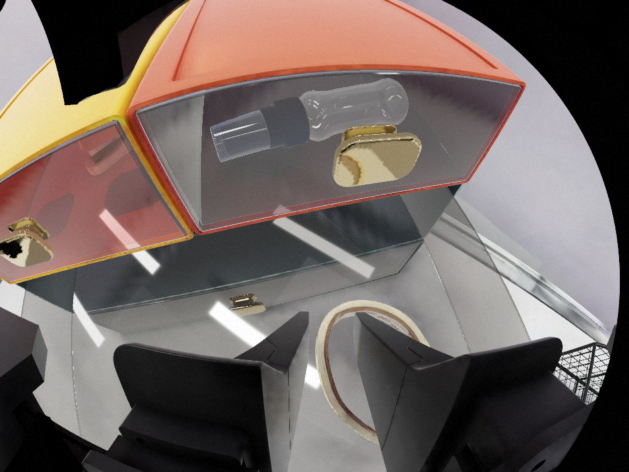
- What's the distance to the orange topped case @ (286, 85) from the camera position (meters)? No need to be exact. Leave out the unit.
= 0.07
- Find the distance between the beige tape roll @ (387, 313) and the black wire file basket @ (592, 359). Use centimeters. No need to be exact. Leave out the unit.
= 21
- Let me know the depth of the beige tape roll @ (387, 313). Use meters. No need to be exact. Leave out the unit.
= 0.17
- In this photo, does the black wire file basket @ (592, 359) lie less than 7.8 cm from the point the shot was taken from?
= no
